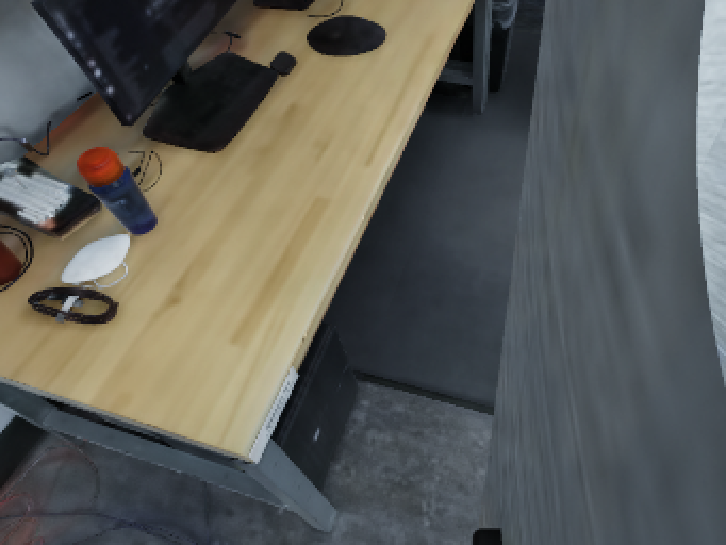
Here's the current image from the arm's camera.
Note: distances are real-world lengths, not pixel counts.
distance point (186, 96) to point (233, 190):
1.3 feet
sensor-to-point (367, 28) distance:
5.2 feet
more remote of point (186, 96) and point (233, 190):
point (186, 96)
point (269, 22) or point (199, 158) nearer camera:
point (199, 158)
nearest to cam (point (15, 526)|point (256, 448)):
point (256, 448)
